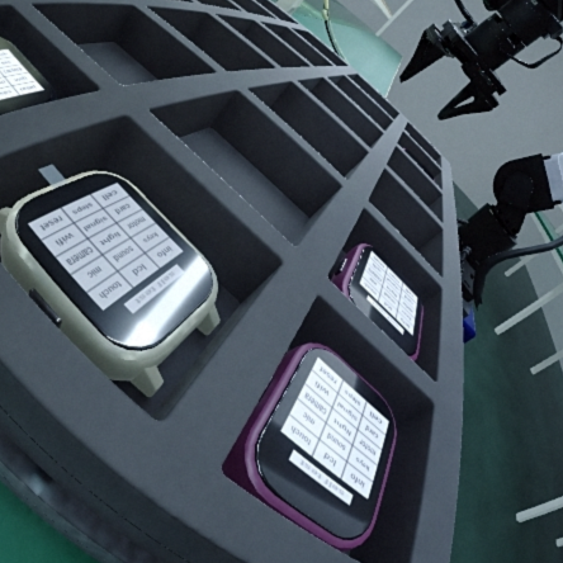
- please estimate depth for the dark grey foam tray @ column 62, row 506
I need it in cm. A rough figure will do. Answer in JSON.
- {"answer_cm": 7}
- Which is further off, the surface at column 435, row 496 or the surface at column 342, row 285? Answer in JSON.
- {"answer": "surface at column 342, row 285"}
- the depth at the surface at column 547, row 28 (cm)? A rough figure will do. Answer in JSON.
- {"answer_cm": 32}
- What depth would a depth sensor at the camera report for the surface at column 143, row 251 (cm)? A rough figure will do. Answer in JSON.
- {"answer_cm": 9}
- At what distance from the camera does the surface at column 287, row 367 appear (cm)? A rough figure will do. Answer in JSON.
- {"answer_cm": 10}
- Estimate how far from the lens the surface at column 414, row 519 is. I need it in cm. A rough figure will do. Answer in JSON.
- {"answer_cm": 8}
